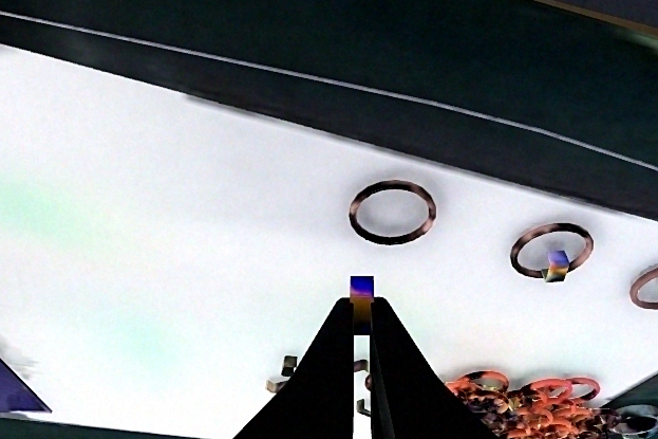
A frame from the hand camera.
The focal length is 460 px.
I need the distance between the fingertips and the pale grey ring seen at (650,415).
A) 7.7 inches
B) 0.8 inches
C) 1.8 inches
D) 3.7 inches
A
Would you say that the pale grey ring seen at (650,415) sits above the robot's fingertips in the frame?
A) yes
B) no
B
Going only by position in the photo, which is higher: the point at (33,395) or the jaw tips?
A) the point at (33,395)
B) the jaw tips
B
